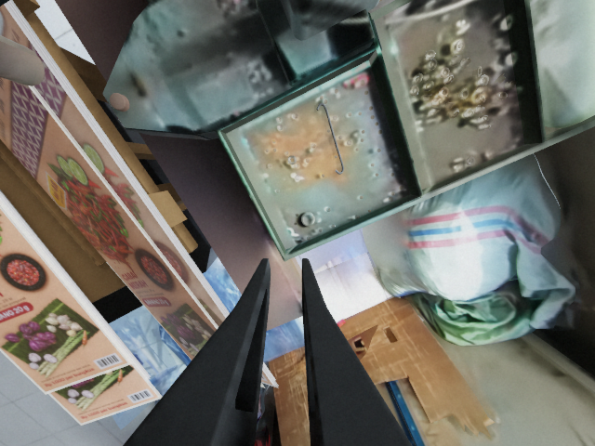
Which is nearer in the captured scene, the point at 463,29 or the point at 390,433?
the point at 390,433

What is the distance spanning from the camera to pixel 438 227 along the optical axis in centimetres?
66.5

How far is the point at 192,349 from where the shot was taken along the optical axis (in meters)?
0.246

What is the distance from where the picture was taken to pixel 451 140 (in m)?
0.183

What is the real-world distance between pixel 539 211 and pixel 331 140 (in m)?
0.851

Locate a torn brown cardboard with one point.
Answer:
(438, 373)

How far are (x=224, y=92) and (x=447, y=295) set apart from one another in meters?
0.937

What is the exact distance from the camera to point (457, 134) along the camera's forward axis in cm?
18.1

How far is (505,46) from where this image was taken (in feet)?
0.540

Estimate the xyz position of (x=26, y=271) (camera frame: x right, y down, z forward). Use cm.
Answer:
(-29.3, 5.3, 22.0)

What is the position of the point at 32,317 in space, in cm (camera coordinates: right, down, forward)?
(-30.7, 10.9, 23.6)

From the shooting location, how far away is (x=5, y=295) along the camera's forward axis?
0.227m

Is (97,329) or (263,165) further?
(97,329)

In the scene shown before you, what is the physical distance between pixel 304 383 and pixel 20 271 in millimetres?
1053

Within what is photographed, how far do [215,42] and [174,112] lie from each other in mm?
60

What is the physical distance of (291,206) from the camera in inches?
7.73

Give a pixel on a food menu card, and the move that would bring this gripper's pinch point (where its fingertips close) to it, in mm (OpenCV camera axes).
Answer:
[84, 407], offset (-287, 231, 168)

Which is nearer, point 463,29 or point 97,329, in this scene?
point 463,29

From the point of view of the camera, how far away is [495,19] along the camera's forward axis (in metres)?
0.160
